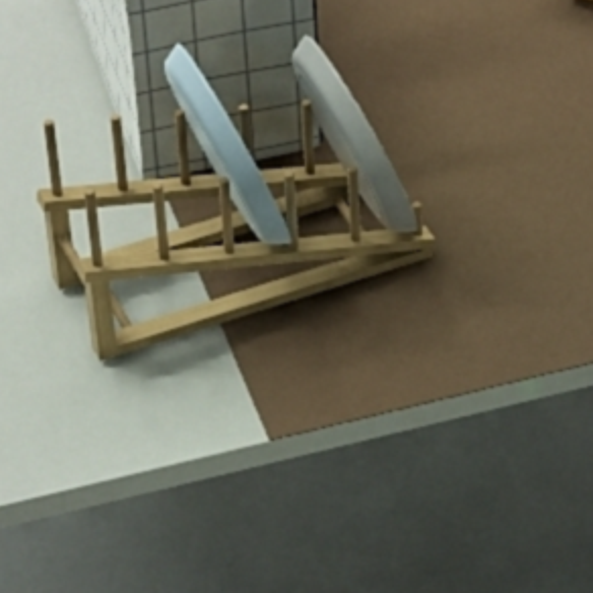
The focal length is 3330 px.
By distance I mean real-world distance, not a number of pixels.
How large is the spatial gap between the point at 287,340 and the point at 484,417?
1.031 meters

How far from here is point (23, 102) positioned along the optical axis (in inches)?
118.60

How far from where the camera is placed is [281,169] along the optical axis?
9.364 ft

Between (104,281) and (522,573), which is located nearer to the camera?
(104,281)

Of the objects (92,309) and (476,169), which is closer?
(92,309)

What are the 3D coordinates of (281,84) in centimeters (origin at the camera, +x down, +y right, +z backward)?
(-18.4, -1.3, -288.4)

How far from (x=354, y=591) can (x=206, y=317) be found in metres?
0.866

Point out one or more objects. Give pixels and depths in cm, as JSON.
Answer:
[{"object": "wooden plate rack", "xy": [193, 258], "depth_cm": 272.4}, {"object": "light blue plate", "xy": [262, 224], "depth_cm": 268.7}, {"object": "gray plate", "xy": [327, 90], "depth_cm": 270.9}]

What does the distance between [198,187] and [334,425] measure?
260mm

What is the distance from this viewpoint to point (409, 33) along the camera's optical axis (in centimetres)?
306.1

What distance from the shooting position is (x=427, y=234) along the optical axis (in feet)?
9.240

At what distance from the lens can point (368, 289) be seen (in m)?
2.799

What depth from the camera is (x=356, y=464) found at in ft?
12.176

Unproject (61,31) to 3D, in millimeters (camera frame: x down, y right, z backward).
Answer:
(-245, -217, -3089)

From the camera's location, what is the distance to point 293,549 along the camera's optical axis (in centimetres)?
361.7

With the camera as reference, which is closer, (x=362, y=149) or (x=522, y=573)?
(x=362, y=149)

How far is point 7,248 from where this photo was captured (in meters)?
2.862

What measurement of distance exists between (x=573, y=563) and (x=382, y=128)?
0.793m
